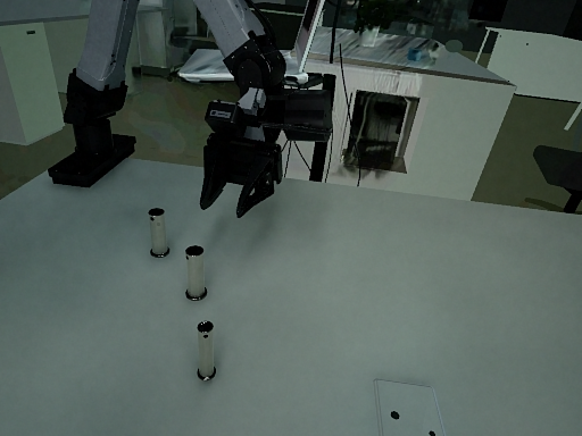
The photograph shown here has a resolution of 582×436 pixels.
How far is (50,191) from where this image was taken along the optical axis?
645 millimetres

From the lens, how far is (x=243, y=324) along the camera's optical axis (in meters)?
0.435

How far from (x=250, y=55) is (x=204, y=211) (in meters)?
0.253

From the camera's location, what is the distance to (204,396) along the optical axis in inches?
13.99

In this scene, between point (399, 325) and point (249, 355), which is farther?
point (399, 325)

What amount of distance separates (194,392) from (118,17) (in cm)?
52.9

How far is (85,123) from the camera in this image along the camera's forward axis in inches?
26.17

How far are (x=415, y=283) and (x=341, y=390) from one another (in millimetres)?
208

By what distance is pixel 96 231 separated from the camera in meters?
0.561

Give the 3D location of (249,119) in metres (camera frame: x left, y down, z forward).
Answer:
(0.049, -0.117, 0.462)

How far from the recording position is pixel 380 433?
0.337 meters

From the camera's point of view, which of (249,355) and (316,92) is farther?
(316,92)

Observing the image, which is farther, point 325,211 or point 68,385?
point 325,211

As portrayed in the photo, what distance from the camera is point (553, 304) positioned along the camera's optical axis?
514mm

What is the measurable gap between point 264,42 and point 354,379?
1.501 feet

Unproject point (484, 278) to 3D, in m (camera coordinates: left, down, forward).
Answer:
(-0.274, 0.086, 0.550)

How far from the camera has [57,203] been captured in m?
0.614
